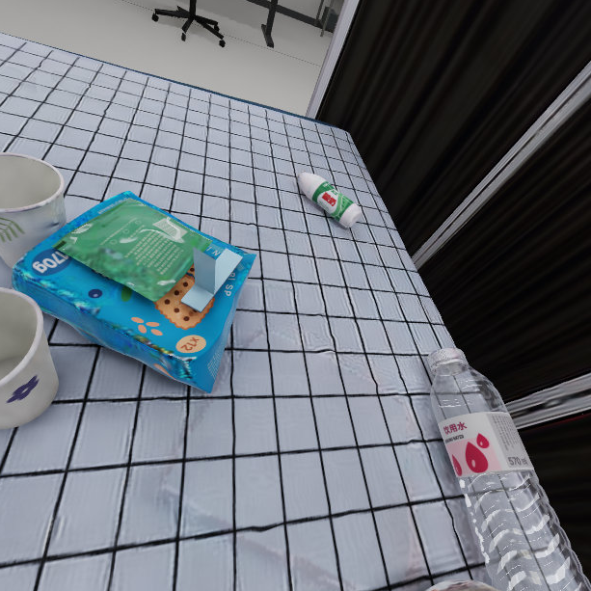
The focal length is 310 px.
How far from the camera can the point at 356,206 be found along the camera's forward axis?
462mm

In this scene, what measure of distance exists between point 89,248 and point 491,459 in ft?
1.23

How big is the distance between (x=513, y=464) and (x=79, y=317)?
1.199 feet

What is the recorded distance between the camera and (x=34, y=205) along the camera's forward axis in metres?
0.23

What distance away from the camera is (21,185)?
0.883 ft

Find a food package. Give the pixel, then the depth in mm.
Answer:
(146, 267), 256 mm

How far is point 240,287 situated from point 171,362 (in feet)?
0.30

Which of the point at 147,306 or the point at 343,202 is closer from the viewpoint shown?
the point at 147,306

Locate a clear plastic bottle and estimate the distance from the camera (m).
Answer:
(492, 477), 0.255 m

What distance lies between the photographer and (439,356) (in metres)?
0.33

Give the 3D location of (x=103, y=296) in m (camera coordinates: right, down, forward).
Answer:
(-0.152, 0.001, 0.241)

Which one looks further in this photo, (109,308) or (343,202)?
(343,202)

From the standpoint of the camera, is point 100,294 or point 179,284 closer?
point 100,294

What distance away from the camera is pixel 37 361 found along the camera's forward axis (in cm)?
18.1

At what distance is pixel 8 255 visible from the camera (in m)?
0.26

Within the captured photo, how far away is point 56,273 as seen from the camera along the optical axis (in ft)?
0.78

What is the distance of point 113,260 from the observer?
9.89 inches

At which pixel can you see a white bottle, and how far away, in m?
(349, 208), 0.459 m

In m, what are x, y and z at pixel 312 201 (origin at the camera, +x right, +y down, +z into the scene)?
(0.027, -0.151, 0.489)

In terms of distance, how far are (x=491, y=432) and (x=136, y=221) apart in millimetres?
366
